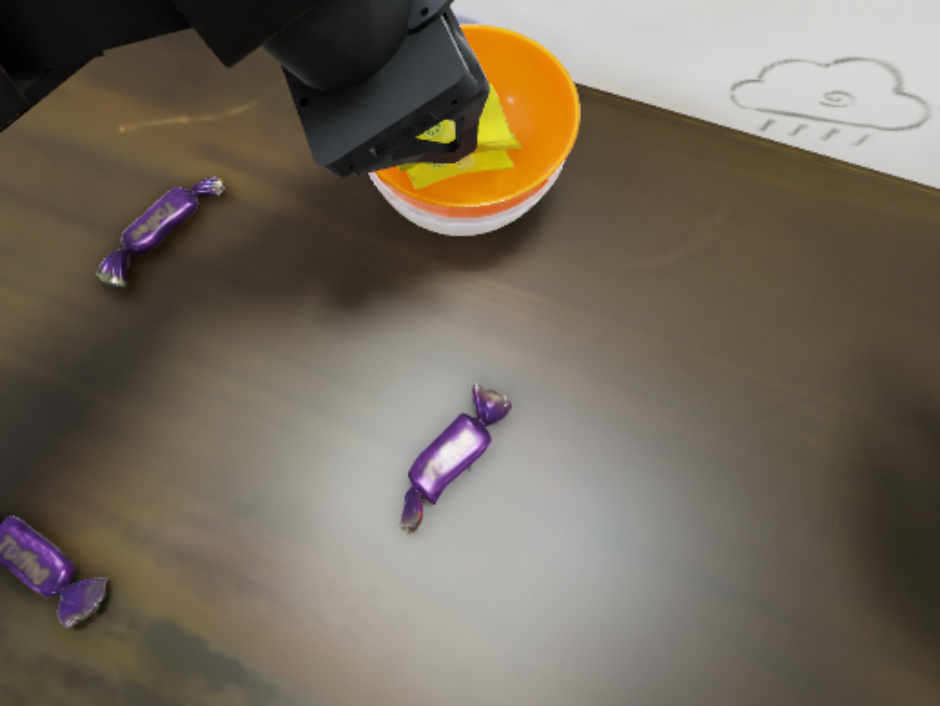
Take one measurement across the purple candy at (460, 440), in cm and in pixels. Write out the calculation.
True size ~ 8.2 cm
Endpoints: (401, 518), (497, 393)
Size in pixels = sqrt((497 - 401)**2 + (518 - 393)**2) = 158 px
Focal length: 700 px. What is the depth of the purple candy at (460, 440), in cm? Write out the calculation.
Distance from the camera = focal length * true size / size in pixels = 700 * 8.2 / 158 = 36.3 cm
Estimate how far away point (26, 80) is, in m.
0.209
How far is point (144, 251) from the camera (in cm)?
42.8
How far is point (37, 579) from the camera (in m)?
0.352
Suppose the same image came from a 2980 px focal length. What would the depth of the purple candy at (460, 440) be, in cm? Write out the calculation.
Distance from the camera = focal length * true size / size in pixels = 2980 * 8.2 / 158 = 154.7 cm
